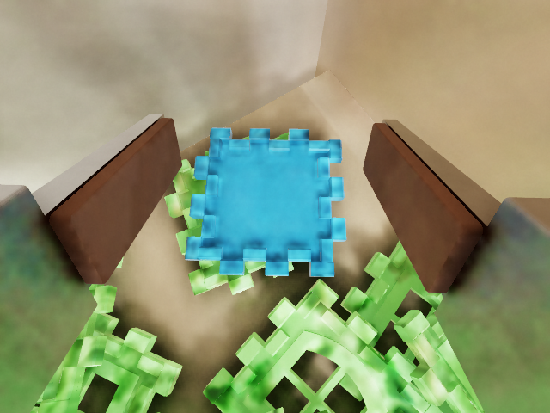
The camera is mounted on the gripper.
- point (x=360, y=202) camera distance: 10.2cm
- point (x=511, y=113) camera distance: 6.5cm
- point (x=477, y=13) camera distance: 6.0cm
